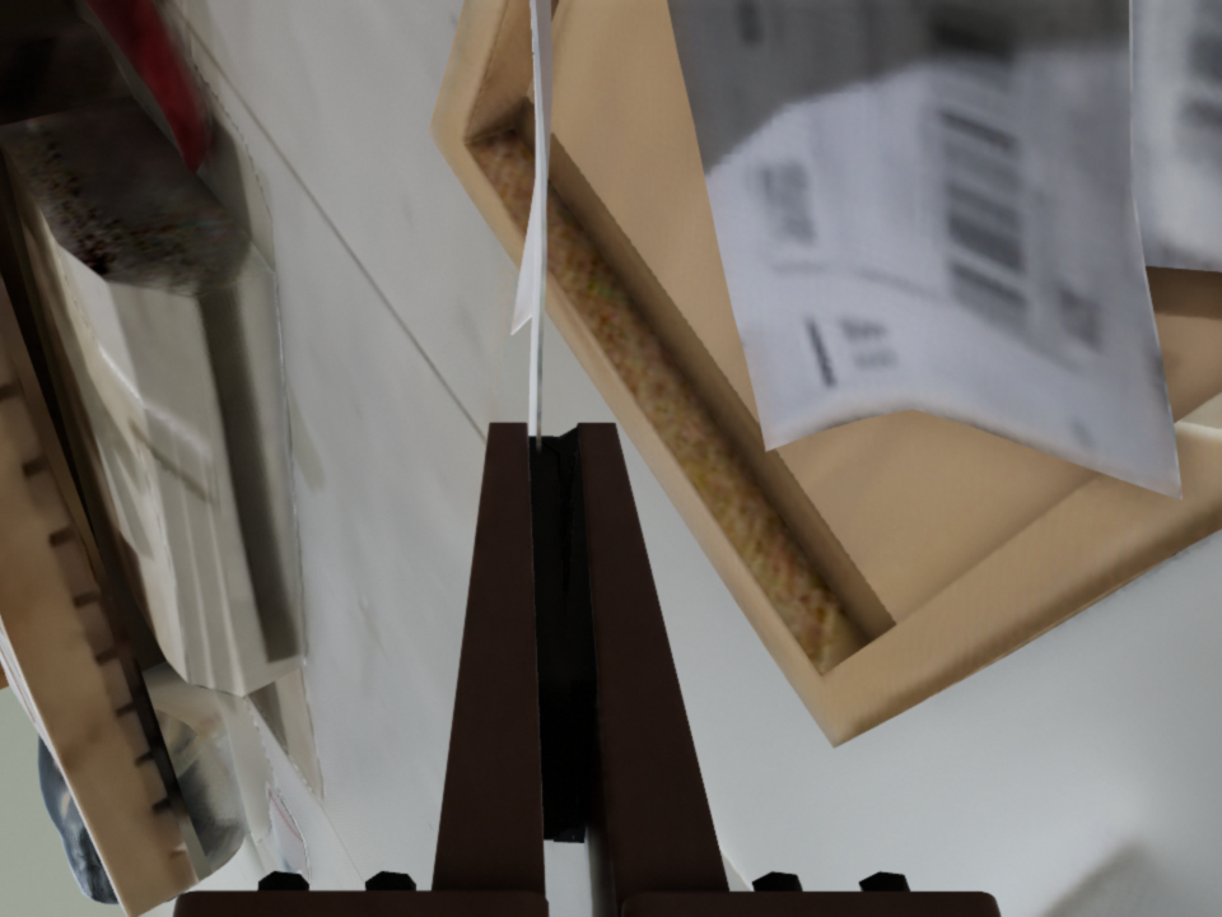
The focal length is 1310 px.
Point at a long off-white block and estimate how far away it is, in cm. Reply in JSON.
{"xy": [195, 561], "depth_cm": 68.6}
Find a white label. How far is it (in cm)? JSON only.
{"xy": [928, 190], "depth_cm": 17.6}
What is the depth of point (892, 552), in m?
0.257
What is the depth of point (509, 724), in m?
0.113
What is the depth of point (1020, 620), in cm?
21.4
